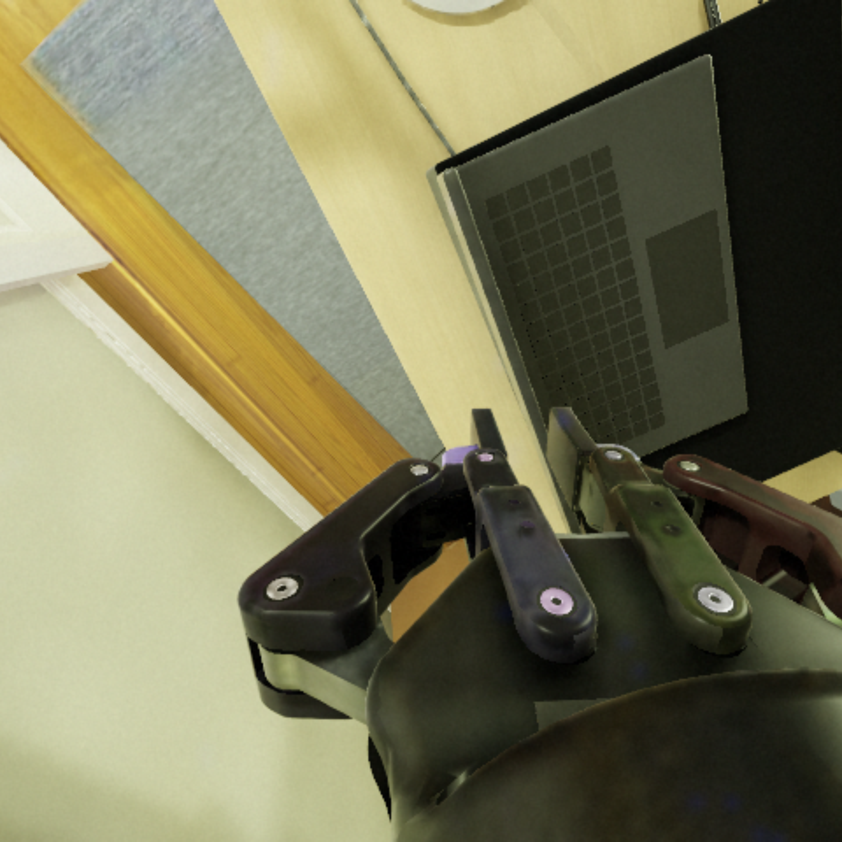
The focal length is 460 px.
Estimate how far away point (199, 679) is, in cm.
88.1
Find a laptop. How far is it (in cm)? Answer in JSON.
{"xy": [651, 325], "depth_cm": 44.7}
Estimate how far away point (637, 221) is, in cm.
40.4
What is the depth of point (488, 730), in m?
0.061
